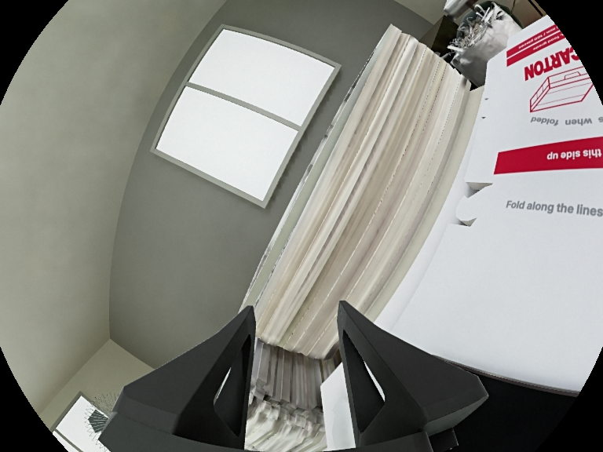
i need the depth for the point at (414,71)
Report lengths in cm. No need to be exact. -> 29 centimetres
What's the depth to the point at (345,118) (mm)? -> 310 millimetres
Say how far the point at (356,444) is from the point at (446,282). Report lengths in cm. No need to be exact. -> 18 centimetres
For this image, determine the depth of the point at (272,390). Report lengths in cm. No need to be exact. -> 32 centimetres
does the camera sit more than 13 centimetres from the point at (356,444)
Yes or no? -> No
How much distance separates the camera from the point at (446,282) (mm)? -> 183 millimetres
